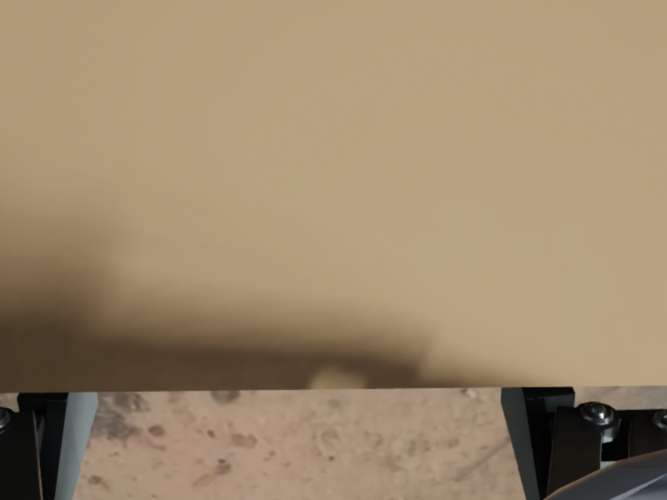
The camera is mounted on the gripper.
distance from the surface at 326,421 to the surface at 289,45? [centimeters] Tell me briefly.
About 21.7 centimetres apart.
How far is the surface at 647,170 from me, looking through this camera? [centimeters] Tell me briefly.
It's 13.4 centimetres away.
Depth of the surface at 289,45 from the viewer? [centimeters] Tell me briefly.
Roughly 12.2 centimetres.
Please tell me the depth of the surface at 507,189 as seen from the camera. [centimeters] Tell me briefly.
About 13.5 centimetres from the camera.
